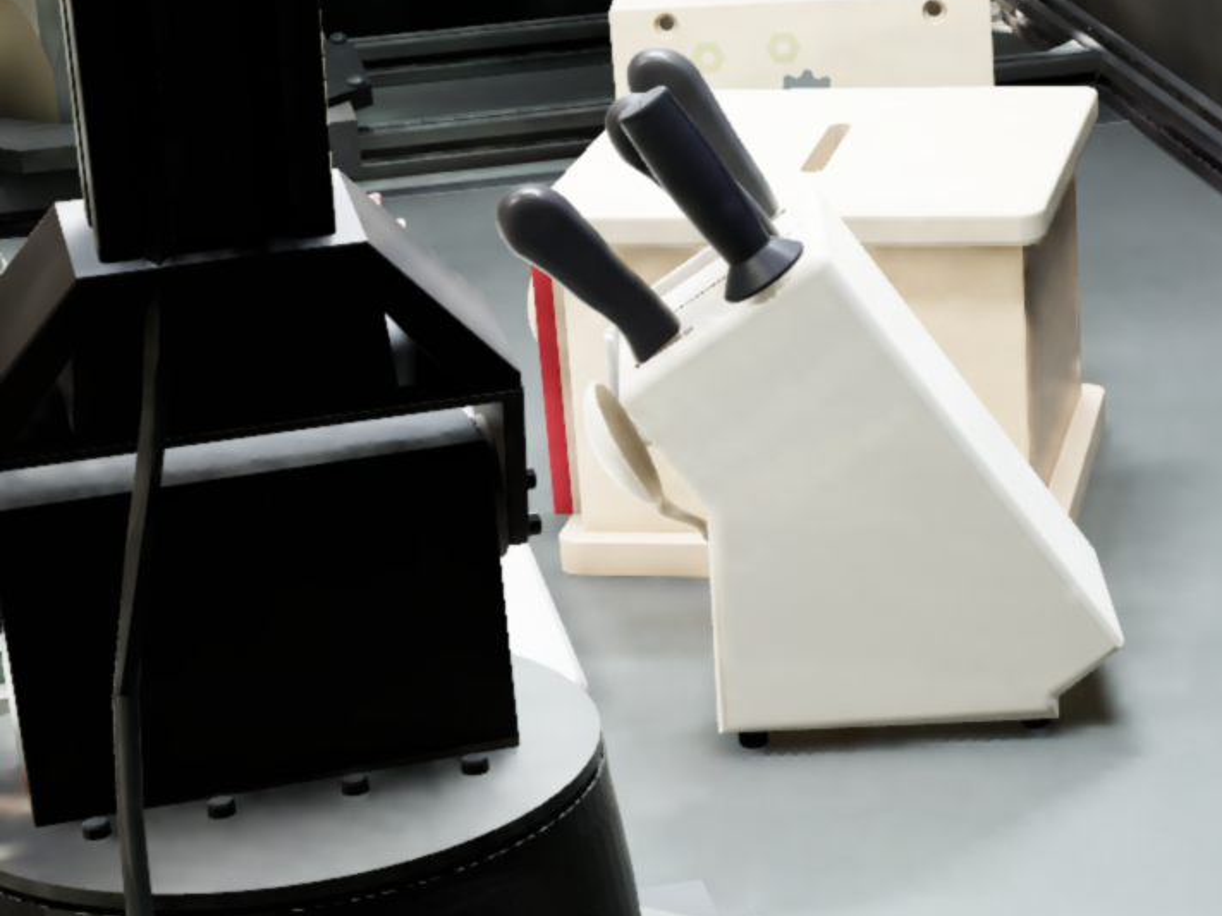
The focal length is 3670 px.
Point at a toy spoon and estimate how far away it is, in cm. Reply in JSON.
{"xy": [621, 433], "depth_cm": 95.6}
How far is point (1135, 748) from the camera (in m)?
0.957
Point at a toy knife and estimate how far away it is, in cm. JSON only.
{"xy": [580, 253], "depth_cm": 91.4}
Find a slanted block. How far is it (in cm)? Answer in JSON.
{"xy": [839, 610], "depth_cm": 94.9}
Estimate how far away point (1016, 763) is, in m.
0.952
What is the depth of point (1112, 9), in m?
1.661
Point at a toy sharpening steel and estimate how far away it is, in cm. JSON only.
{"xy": [698, 191], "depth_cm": 90.7}
